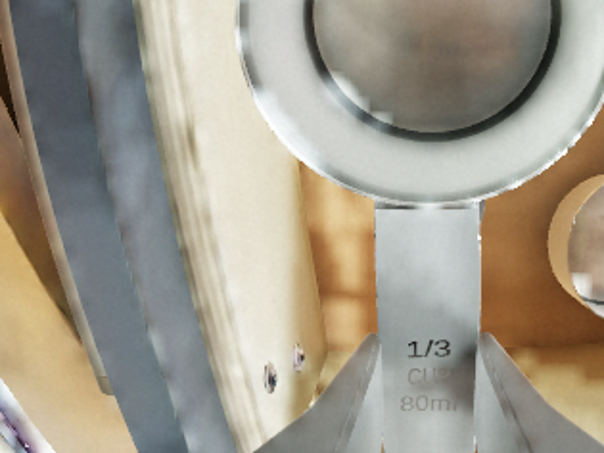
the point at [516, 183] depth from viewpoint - 10.1 centimetres
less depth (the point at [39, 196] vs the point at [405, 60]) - the point at [405, 60]
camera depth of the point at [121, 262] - 16.0 centimetres
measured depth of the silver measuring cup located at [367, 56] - 13.0 centimetres
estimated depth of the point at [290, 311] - 24.7 centimetres
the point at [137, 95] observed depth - 16.5 centimetres
